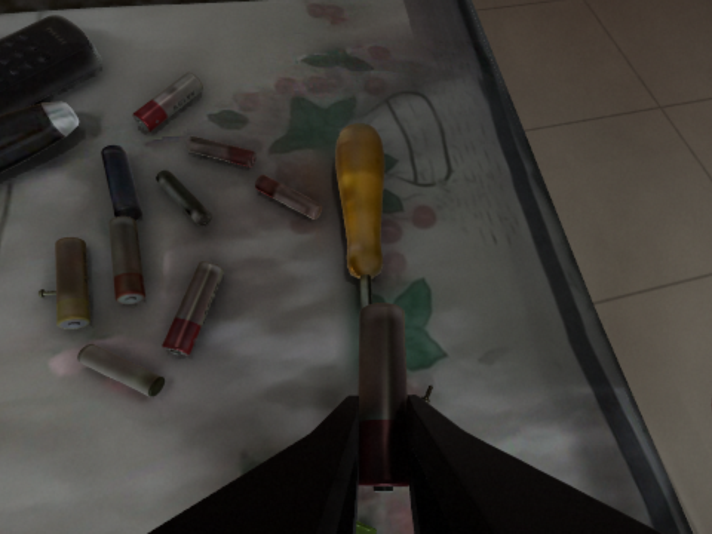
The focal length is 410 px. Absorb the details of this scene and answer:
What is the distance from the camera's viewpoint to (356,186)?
23.5cm

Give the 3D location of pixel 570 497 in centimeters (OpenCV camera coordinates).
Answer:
(2.6, 2.8, 5.0)

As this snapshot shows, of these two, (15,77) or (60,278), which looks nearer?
(60,278)

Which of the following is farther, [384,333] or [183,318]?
[183,318]

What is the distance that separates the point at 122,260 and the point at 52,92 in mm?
153

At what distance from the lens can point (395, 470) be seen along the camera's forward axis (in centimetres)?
10.2

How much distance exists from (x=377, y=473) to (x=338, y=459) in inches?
1.75

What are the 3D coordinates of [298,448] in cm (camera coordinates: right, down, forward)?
(-0.9, 3.0, 6.8)

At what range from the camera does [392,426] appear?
10.7 cm

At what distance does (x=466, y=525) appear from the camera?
5.2 centimetres

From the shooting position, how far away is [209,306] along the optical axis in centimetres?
22.5

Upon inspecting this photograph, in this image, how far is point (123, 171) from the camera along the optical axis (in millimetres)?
251

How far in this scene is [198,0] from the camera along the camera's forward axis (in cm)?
33.8

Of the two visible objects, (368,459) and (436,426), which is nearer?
(436,426)

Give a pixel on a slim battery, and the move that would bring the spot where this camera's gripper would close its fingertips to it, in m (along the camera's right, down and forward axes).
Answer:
[233, 155], offset (-0.084, -0.111, 0.150)

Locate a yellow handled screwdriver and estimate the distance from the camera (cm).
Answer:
(356, 192), 23.4 cm

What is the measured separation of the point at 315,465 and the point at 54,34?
1.153 ft

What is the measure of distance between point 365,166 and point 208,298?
113mm

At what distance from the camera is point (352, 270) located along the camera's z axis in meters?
0.226

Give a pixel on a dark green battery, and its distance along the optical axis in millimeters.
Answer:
[195, 203], 246 millimeters
